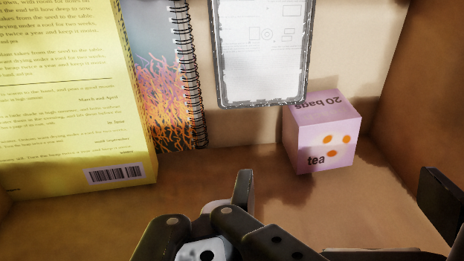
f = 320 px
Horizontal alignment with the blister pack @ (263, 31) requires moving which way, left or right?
left

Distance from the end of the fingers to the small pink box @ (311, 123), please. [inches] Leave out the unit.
4.9

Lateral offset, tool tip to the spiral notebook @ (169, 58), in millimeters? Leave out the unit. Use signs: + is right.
-121

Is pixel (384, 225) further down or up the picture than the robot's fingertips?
down

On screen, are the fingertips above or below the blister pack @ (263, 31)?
below

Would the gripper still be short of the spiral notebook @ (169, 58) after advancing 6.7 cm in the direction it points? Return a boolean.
true

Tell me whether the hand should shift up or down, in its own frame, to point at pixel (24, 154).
down

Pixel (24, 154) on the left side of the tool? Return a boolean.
true

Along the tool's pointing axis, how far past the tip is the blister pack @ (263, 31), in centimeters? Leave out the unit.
12.1

